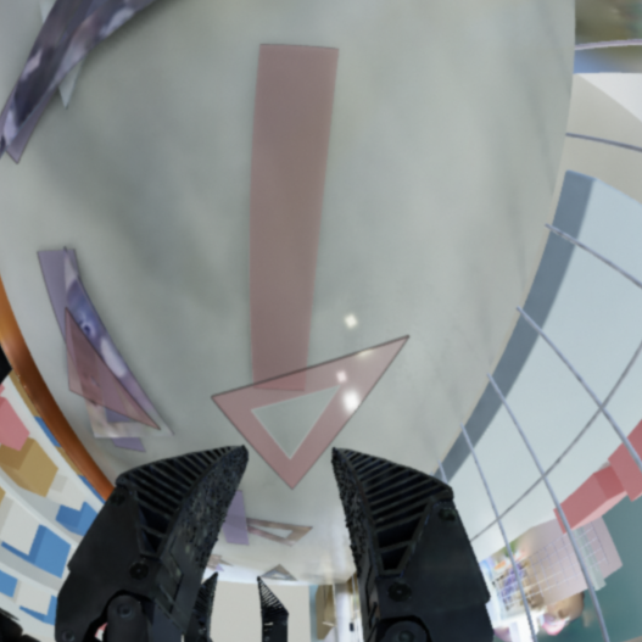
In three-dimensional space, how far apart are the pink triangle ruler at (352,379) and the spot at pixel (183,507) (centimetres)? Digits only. 6.4
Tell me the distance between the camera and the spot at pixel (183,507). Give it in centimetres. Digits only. 6.6
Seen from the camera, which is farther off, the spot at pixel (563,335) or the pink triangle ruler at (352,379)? spot at pixel (563,335)
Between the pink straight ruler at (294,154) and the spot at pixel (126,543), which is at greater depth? pink straight ruler at (294,154)
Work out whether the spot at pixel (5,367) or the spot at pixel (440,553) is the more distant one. spot at pixel (5,367)
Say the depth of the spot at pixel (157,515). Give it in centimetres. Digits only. 6.3
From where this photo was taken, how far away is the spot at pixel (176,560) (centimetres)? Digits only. 5.5
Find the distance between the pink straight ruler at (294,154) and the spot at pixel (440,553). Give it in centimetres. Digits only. 13.0
